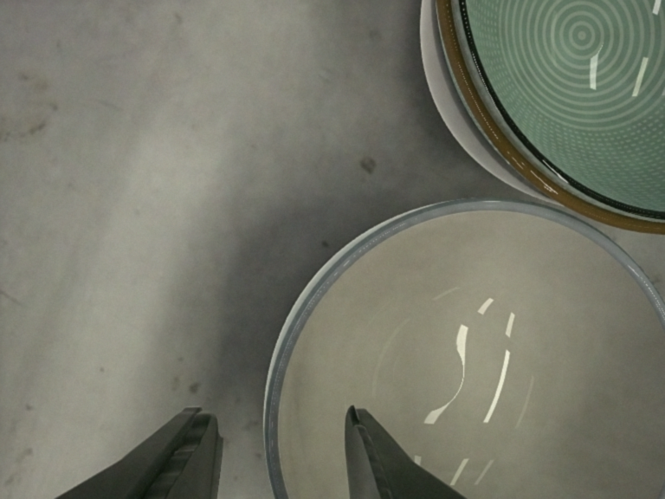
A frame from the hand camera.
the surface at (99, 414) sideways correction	Left by 6.2 cm
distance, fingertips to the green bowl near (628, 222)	9.3 cm
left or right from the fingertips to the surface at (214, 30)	Left
